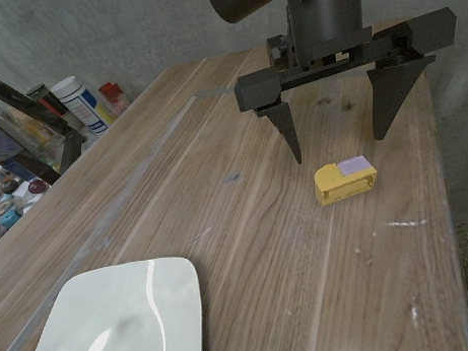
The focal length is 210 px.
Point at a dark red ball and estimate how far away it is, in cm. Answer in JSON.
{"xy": [40, 186], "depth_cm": 75.7}
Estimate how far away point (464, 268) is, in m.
0.876
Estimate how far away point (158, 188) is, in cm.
38.0
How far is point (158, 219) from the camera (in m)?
0.334
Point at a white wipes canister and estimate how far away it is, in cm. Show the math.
Position in the image: (95, 116)
Edge pixels: (74, 114), (92, 95)
Apparent size = √((92 - 74)² + (114 - 95)²) = 26 px
True size ≈ 10.1 cm
Depth = focal length · true size / apparent size = 210 · 10.1 / 26 = 81.6 cm
